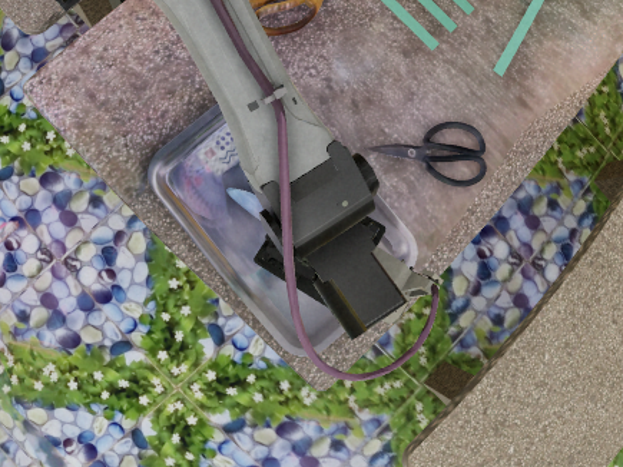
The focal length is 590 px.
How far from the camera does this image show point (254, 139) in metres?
0.383

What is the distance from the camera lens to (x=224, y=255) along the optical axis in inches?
27.14

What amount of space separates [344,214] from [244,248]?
0.296m

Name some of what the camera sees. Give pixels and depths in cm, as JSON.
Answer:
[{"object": "black scissors", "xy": [406, 153], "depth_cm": 72.3}]

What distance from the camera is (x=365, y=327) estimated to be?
45.3cm

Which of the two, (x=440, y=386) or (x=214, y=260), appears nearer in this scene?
(x=214, y=260)

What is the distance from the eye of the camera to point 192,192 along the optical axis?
682 millimetres

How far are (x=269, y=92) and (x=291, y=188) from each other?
6.8 centimetres

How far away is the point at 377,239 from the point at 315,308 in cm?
14.2

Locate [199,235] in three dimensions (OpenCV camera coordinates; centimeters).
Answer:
(-12.7, 0.4, 67.4)

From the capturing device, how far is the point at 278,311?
698 mm

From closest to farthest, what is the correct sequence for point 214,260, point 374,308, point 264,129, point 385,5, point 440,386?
point 264,129, point 374,308, point 214,260, point 385,5, point 440,386

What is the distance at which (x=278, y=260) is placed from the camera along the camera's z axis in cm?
59.1

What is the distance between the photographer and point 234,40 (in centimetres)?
35.1

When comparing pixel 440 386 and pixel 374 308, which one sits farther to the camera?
pixel 440 386

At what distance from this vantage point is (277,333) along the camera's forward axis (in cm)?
67.7

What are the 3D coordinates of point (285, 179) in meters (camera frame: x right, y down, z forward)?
(-0.017, -0.035, 0.386)

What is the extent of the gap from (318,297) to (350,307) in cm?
14.2
